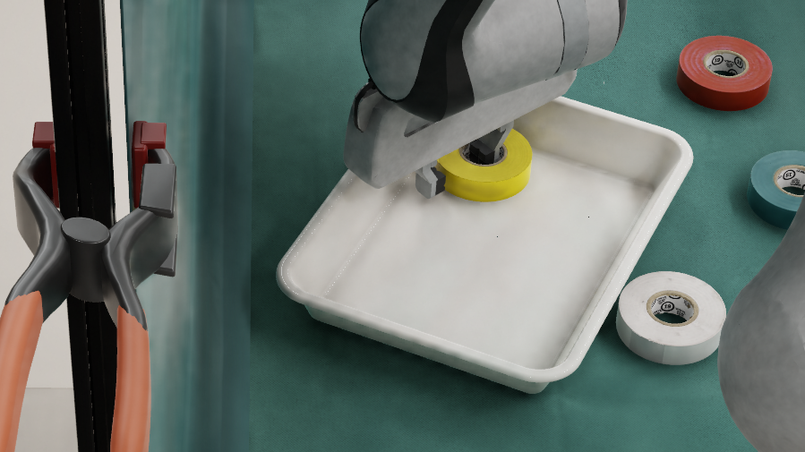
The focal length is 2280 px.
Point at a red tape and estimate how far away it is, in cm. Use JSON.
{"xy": [740, 96], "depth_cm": 180.5}
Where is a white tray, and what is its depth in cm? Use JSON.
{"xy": [398, 267], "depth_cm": 166.1}
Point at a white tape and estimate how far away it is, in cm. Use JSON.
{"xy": [697, 313], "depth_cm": 161.3}
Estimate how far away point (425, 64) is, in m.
1.445
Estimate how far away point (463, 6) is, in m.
1.400
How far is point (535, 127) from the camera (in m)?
1.760
